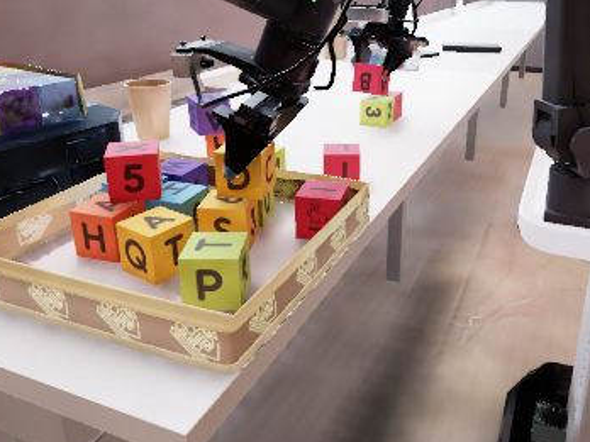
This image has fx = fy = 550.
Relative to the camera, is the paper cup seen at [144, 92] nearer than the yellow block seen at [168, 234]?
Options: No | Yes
No
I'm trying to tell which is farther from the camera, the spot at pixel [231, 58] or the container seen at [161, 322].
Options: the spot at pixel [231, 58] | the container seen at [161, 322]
the spot at pixel [231, 58]
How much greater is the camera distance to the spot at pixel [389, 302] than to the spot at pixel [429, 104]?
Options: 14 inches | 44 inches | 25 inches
25 inches
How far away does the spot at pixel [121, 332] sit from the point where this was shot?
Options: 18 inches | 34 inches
18 inches
